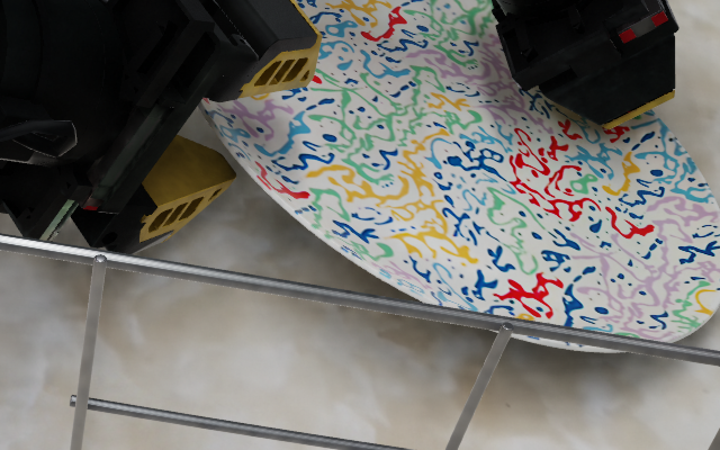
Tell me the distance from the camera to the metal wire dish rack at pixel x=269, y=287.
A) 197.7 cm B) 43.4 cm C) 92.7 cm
B) 43.4 cm
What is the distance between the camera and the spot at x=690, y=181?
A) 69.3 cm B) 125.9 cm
A) 69.3 cm
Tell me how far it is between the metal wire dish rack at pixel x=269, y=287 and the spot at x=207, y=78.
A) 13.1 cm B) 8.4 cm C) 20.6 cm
B) 8.4 cm
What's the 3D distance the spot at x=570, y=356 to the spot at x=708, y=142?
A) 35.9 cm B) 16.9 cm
B) 16.9 cm
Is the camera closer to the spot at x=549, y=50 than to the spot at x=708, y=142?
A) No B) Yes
B) Yes
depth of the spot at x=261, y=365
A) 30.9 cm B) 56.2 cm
B) 56.2 cm
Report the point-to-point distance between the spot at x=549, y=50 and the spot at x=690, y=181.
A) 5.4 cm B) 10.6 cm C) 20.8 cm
B) 10.6 cm
